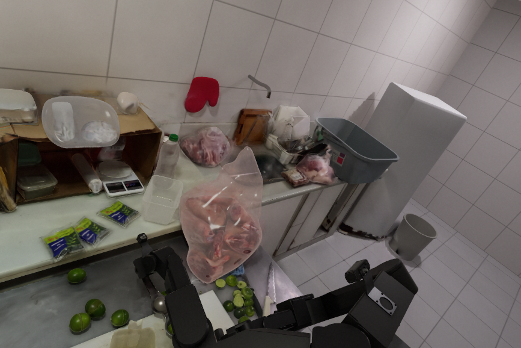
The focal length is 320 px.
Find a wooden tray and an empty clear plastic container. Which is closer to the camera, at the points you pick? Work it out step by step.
Wooden tray: at (259, 126), depth ≈ 227.3 cm
Empty clear plastic container: at (155, 201), depth ≈ 142.7 cm
Comparison: 142.7 < 227.3
Closer to the camera: empty clear plastic container
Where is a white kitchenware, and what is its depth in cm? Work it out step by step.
Position in the image: (285, 118)
Edge pixels: (271, 121), (310, 124)
Apparent size = √((310 − 271)² + (124 − 121)²) = 39 px
Real size ≈ 29.5 cm
Distance = focal length × real size / apparent size = 320 × 29.5 / 39 = 242.1 cm
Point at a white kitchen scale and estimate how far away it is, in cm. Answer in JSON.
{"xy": [113, 179], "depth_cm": 139.9}
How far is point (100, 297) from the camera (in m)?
1.086
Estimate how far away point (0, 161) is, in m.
1.264
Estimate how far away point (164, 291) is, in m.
1.168
